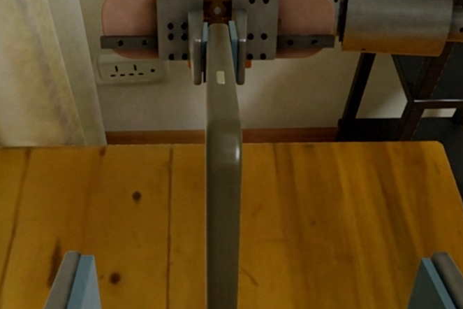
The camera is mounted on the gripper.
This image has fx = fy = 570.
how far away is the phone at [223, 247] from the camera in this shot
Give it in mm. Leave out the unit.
184
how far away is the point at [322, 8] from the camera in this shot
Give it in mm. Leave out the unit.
349
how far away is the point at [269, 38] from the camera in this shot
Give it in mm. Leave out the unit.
344
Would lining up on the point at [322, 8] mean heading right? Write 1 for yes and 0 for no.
1
